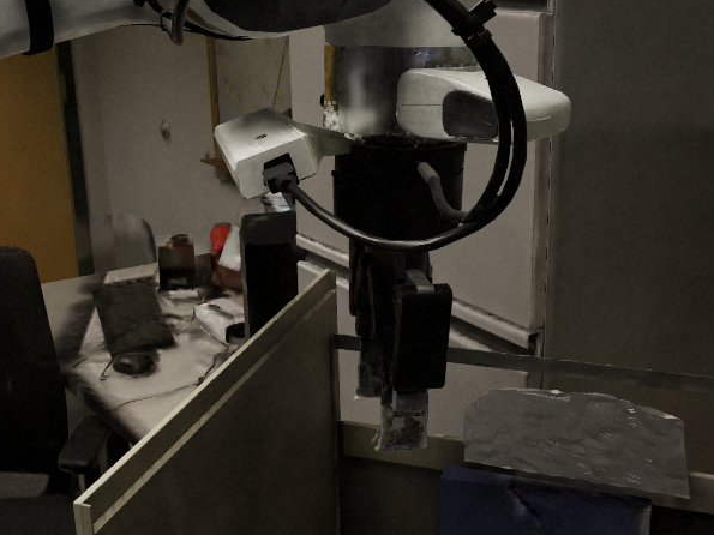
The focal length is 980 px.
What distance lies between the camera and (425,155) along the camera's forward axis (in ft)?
1.692

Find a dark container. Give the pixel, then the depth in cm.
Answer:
[177, 275], 245.8 cm

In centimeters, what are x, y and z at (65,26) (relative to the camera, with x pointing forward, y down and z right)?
(52.3, -13.3, -16.1)

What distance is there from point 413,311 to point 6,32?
0.261 metres

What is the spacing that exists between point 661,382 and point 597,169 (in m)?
0.227

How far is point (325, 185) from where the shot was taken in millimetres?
1071

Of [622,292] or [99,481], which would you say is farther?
[622,292]

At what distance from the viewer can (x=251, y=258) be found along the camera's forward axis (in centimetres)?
162.2

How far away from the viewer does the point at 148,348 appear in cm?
210.3

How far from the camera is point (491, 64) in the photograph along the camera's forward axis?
0.349m

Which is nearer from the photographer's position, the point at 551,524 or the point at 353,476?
the point at 551,524

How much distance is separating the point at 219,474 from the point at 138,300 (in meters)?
1.839

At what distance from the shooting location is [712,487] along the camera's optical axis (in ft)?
2.326

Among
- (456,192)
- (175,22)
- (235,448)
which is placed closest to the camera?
(175,22)

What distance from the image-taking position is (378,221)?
0.527 meters

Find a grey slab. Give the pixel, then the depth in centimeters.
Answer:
(591, 443), 72.1 centimeters

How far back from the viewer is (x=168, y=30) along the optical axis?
484mm

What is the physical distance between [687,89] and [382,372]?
0.494m

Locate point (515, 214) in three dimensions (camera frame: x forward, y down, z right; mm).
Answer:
(836, -45, 133)
